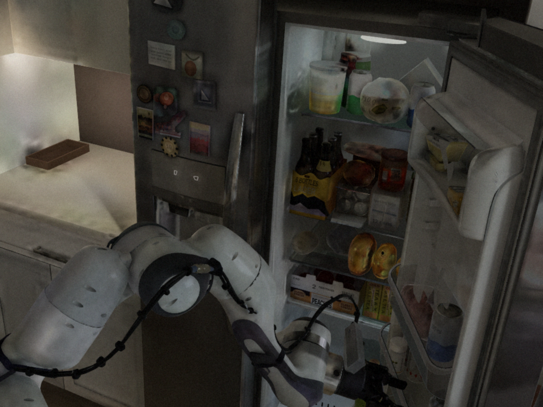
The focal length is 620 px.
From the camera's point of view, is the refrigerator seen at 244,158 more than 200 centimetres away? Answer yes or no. no
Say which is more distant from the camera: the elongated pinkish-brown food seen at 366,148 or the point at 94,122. the point at 94,122
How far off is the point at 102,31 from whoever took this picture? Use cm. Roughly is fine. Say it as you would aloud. two hundred seventeen centimetres
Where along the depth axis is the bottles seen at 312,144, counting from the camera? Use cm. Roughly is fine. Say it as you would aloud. one hundred eighty-nine centimetres
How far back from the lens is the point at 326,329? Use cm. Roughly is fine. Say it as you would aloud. one hundred twenty-five centimetres
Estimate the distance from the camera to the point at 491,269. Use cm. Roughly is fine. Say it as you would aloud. one hundred ten centimetres
